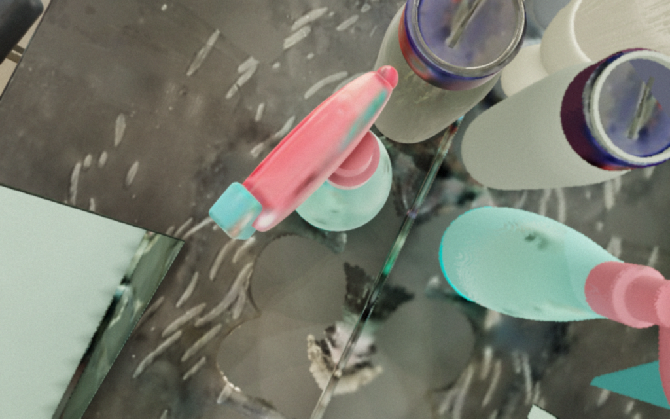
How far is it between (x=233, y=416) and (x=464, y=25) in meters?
0.35

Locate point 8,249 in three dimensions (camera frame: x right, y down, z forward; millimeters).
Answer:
(-185, 22, 199)

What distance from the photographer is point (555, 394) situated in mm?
95

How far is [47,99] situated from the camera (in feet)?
1.05

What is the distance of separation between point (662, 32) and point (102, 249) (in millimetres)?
315

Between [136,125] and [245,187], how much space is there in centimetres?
26.1

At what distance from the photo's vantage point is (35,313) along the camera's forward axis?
0.739ft

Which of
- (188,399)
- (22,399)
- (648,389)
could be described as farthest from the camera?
(188,399)

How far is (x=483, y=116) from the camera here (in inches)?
10.11

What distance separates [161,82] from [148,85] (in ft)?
0.04

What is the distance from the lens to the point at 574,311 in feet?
0.33

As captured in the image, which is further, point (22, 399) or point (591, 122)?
point (22, 399)

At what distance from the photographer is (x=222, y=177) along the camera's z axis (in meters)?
0.32

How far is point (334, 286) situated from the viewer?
32.4 cm

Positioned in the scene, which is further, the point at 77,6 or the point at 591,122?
the point at 77,6

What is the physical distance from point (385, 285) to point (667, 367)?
0.760ft

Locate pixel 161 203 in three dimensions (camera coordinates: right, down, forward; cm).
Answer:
(-15.9, -0.6, 32.2)

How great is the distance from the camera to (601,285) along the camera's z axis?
0.318 feet

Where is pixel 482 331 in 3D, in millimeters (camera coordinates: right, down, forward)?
(58, 48, 139)

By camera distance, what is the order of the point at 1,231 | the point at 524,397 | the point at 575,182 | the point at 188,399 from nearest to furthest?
the point at 524,397 → the point at 575,182 → the point at 1,231 → the point at 188,399

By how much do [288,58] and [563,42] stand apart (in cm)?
22.2

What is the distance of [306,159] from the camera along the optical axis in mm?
122

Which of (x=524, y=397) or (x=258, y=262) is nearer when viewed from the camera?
(x=524, y=397)
